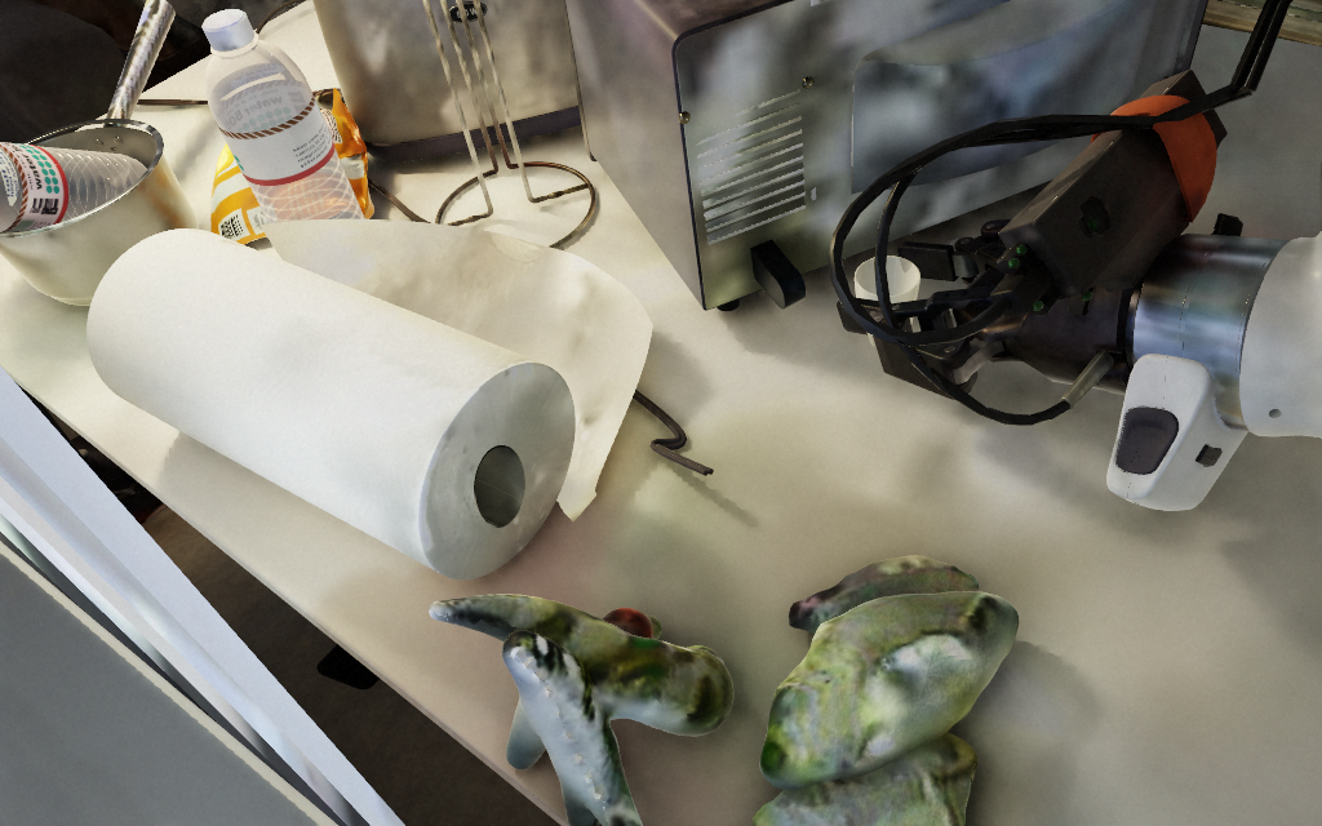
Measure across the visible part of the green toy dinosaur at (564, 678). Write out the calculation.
Actual span ≈ 8.4 cm
Edge pixels: (506, 753), (621, 608)
Span in pixels = sqrt((621 - 506)^2 + (753 - 608)^2) = 185 px
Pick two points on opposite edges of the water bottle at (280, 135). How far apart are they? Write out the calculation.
Actual span ≈ 6.4 cm
Edge pixels: (233, 156), (324, 117)
Span in pixels = sqrt((324 - 233)^2 + (156 - 117)^2) = 99 px
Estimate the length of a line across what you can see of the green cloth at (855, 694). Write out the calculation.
Actual span ≈ 7.9 cm
Edge pixels: (783, 680), (966, 716)
Span in pixels = sqrt((966 - 783)^2 + (716 - 680)^2) = 187 px
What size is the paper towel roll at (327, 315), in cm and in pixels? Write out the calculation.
Actual span ≈ 29.9 cm
Edge pixels: (169, 229), (602, 465)
Span in pixels = sqrt((602 - 169)^2 + (465 - 229)^2) = 493 px
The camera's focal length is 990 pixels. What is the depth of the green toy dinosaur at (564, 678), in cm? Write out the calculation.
Depth = focal length * actual span / span in pixels = 990 * 8.4 / 185 = 45.0 cm
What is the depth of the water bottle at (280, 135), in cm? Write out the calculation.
Depth = focal length * actual span / span in pixels = 990 * 6.4 / 99 = 64.0 cm
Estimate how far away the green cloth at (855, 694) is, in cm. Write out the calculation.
Depth = focal length * actual span / span in pixels = 990 * 7.9 / 187 = 41.8 cm
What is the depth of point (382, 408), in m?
0.476
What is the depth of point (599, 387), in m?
0.615
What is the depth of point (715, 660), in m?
0.445
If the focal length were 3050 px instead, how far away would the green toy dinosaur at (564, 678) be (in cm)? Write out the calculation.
Depth = focal length * actual span / span in pixels = 3050 * 8.4 / 185 = 138.5 cm
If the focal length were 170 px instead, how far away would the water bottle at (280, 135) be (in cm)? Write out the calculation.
Depth = focal length * actual span / span in pixels = 170 * 6.4 / 99 = 11.0 cm
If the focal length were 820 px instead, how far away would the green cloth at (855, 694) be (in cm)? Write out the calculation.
Depth = focal length * actual span / span in pixels = 820 * 7.9 / 187 = 34.6 cm
